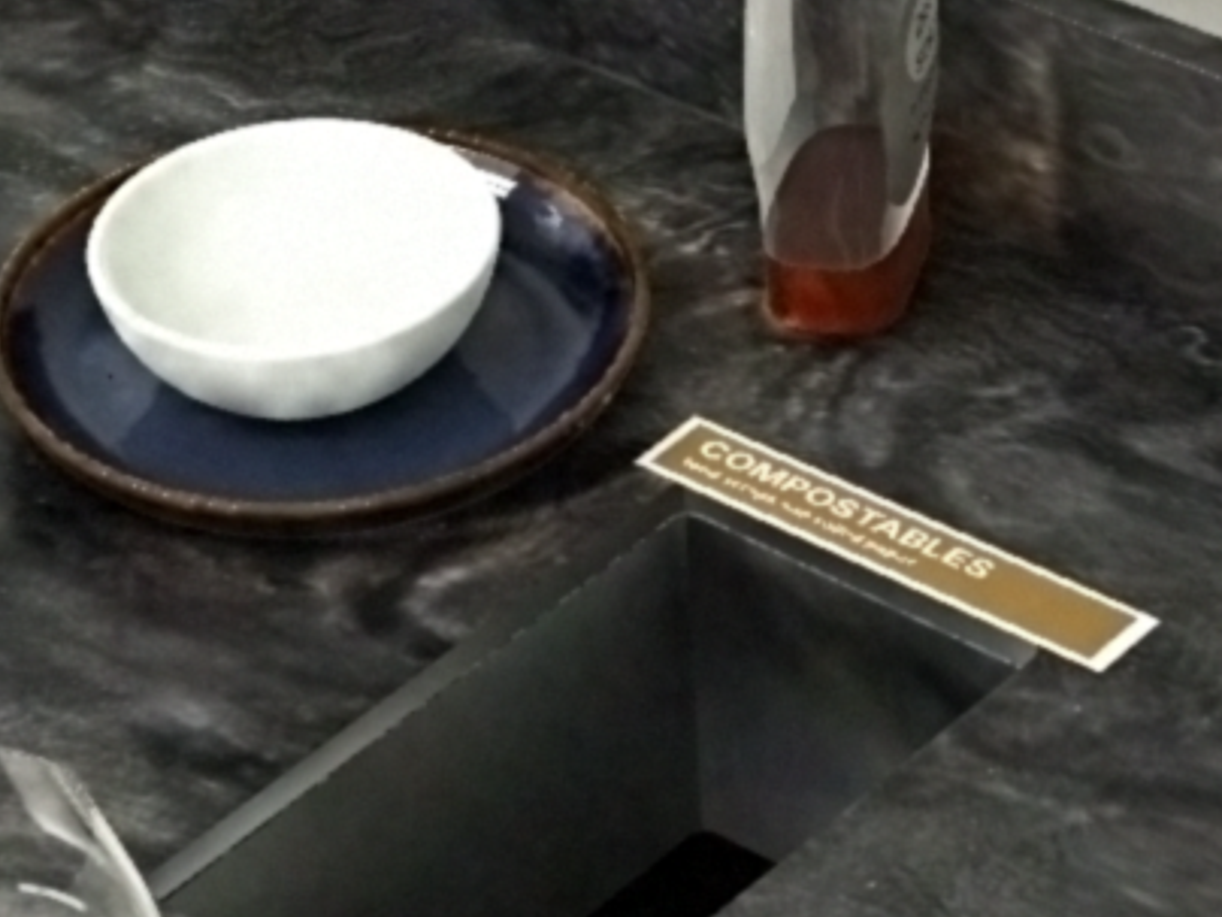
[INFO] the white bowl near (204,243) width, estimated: 0.4 feet
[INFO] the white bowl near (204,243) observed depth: 6.3 feet
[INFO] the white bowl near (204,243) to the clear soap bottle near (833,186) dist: 0.7 feet
